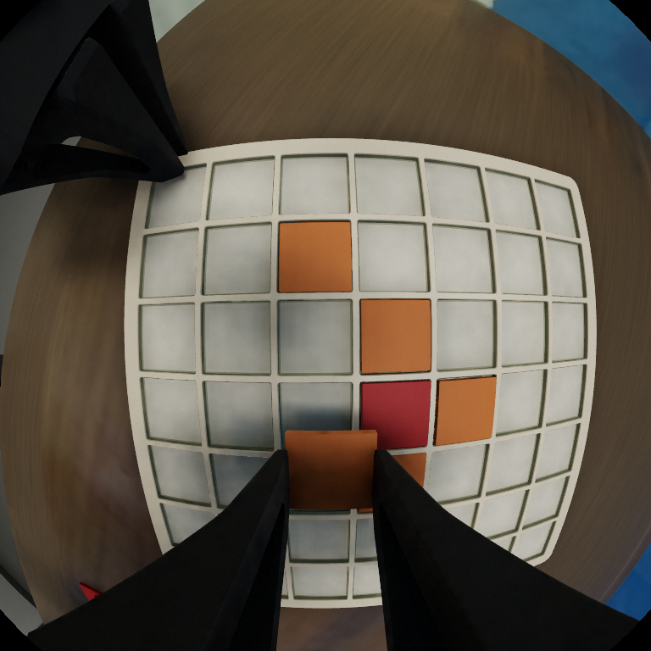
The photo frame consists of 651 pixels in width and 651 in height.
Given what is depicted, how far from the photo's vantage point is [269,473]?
61 mm

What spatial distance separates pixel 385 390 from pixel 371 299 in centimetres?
3.3

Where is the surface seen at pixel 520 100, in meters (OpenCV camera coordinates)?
(0.115, -0.133, 0.113)

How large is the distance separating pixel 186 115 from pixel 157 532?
8.10 inches

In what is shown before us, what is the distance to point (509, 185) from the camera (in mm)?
107

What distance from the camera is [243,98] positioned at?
0.112 meters

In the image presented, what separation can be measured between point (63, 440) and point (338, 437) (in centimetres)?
15.6

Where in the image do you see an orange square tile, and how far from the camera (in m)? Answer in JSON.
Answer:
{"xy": [320, 480], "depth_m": 0.078}

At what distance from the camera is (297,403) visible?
10.6 centimetres

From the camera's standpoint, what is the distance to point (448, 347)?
0.350 ft

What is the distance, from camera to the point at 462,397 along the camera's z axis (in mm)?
103

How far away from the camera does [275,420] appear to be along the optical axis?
103mm

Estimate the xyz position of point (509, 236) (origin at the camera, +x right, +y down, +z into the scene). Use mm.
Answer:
(79, -38, 107)

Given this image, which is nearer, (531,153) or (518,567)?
(518,567)

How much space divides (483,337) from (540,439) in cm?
5.8

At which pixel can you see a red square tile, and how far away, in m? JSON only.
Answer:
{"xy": [408, 426], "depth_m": 0.103}

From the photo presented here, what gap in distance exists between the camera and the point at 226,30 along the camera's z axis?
0.371 ft
